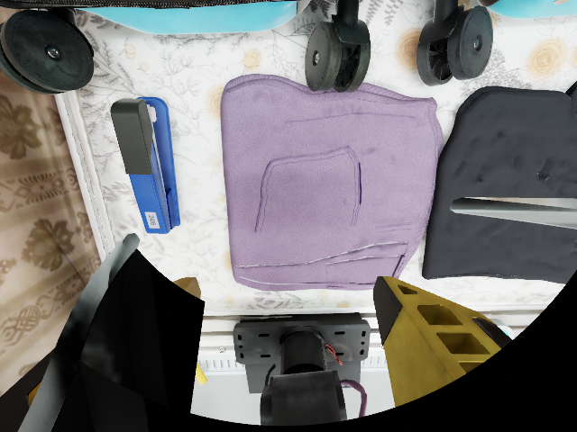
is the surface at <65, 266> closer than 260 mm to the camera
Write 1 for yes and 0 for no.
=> 0
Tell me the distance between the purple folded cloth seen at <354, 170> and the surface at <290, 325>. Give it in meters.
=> It's about 0.234 m.
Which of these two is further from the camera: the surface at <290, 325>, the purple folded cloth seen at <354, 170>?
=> the surface at <290, 325>
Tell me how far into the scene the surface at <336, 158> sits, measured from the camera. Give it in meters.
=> Roughly 0.309 m from the viewpoint.
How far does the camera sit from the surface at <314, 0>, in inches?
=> Close to 10.4 in.
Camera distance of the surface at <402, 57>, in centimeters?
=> The camera is 28.2 cm from the surface at <402, 57>.
